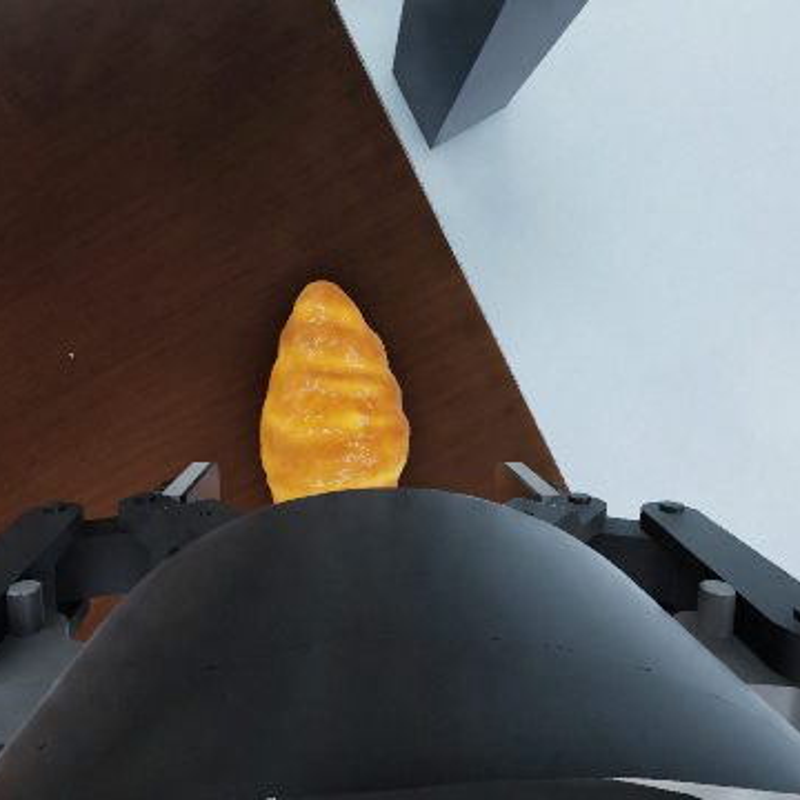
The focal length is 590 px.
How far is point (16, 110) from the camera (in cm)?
28.1
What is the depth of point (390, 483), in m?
0.28
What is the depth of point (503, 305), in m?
1.03
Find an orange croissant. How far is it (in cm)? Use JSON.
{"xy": [338, 441], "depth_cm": 25.6}
